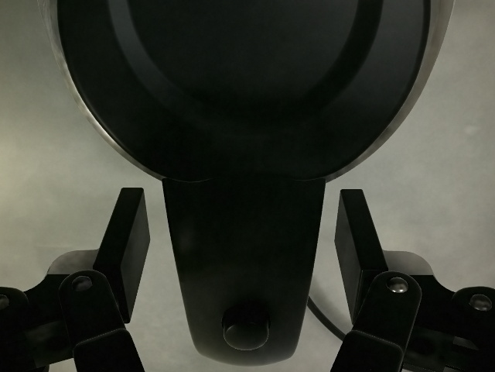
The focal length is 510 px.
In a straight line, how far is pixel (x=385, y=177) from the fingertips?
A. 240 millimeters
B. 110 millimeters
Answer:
A
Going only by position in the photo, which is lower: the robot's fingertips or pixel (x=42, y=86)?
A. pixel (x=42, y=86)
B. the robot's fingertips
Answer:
B
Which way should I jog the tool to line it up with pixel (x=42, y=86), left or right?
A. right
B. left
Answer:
B
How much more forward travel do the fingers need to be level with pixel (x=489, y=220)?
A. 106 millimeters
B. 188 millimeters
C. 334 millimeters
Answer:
B
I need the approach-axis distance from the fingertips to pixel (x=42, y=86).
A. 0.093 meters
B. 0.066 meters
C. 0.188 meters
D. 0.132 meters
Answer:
C
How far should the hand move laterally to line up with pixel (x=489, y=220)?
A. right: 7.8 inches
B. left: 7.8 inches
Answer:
A
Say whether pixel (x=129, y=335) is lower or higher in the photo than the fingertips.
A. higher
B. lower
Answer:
B
